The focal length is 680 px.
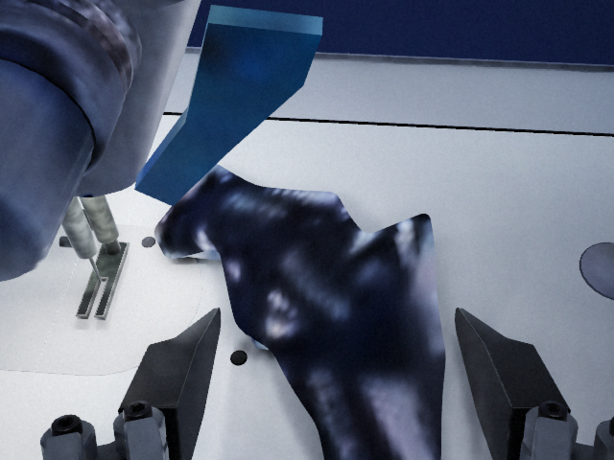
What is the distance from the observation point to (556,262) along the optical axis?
22.2 cm

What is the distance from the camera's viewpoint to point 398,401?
18.2 cm

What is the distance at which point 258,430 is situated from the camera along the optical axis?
0.19 m

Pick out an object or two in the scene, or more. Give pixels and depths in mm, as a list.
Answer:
- black white fabric scrap (291,270): 205 mm

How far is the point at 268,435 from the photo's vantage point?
0.19 metres

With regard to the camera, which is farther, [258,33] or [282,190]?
[282,190]

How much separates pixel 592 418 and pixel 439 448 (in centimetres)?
4.6

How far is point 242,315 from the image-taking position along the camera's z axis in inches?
7.80

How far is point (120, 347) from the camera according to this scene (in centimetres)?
20.6

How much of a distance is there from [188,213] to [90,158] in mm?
137

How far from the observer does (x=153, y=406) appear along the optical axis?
0.464 ft

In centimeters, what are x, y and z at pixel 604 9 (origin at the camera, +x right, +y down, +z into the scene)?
(13.7, -10.2, 30.9)

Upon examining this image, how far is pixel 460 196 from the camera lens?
0.792ft

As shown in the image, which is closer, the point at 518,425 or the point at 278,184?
the point at 518,425

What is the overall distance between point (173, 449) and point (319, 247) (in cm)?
8.7

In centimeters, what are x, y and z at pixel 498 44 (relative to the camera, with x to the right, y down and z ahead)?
(8.4, -8.1, 29.4)

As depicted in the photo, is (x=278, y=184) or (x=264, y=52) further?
(x=278, y=184)

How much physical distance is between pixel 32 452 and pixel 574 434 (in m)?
0.14
